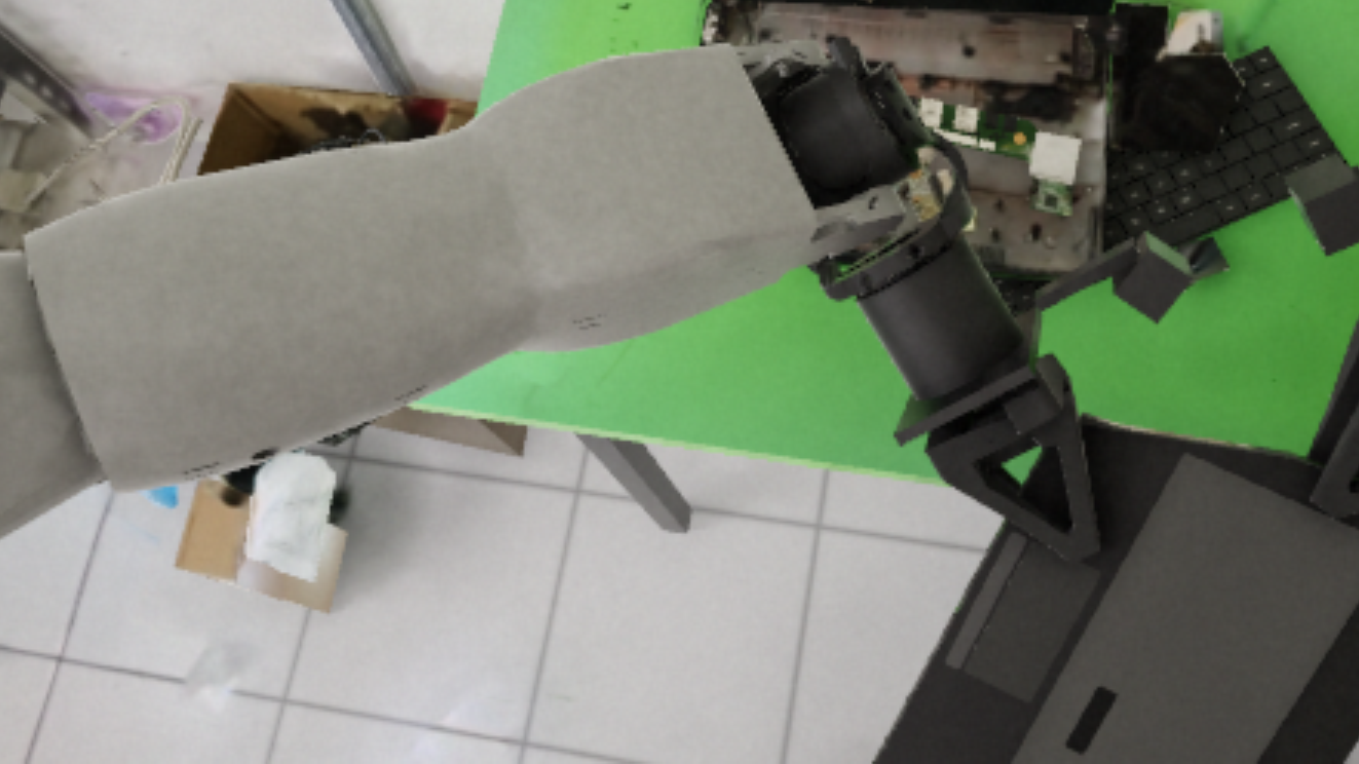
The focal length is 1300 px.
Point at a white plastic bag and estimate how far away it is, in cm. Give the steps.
Pixel: (297, 522)
Opposite edges: (276, 569), (299, 456)
Apparent size = √((299 − 276)² + (569 − 456)²) = 115 px
Real size ≈ 11.6 cm
Distance = focal length × real size / apparent size = 1300 × 11.6 / 115 = 131.1 cm
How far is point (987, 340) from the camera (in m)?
0.563
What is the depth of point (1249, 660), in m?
0.595
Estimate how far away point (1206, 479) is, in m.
0.577
